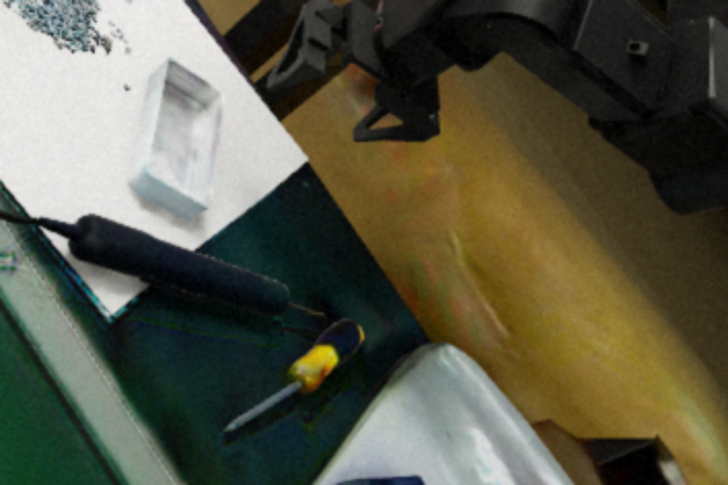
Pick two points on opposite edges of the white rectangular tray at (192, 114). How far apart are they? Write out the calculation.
Real size ≈ 7.2 cm
Opposite edges: (137, 131), (217, 147)
Apparent size = √((217 − 137)² + (147 − 131)²) = 82 px
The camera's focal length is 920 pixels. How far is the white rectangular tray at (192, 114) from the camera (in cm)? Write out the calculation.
Distance from the camera = focal length × real size ÷ apparent size = 920 × 7.2 ÷ 82 = 80.8 cm
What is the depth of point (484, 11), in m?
0.644
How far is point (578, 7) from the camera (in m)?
0.657
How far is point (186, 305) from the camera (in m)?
0.714
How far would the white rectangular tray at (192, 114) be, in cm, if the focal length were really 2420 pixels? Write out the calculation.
Distance from the camera = focal length × real size ÷ apparent size = 2420 × 7.2 ÷ 82 = 212.5 cm
